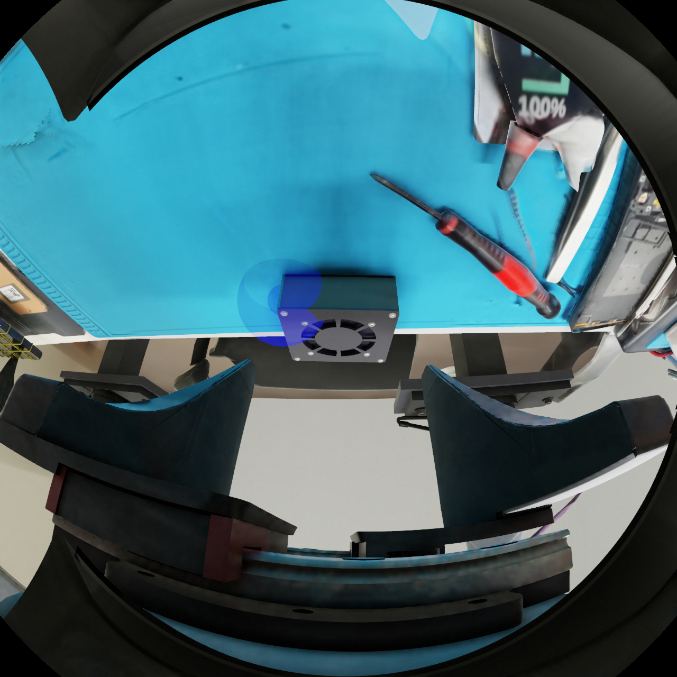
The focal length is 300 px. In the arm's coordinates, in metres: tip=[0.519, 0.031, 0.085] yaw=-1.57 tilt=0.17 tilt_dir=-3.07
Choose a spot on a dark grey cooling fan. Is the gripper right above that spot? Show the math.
Dark grey cooling fan: pixel (325, 327)
Where the gripper would land: (339, 317)
Offset right in the picture ≈ -0.008 m
Offset up in the picture ≈ -0.011 m
Picture right, in the arm's axes = (cos(yaw), sin(yaw)) = (cos(-1.57), sin(-1.57)) = (0.001, -1.000)
Picture up, in the arm's axes = (-sin(yaw), cos(yaw)) = (1.000, 0.001)
Move = offset right × picture right + offset up × picture up = -0.008 × (0.001, -1.000) + (-0.011) × (1.000, 0.001) = (-0.011, 0.008) m
Target = tip + move = (0.519, 0.031) + (-0.011, 0.008) = (0.508, 0.039) m
Length of the move = √((-0.011)² + 0.008²) = 0.014 m
Lined up (within 0.02 m)? 0.014 < 0.02, so yes
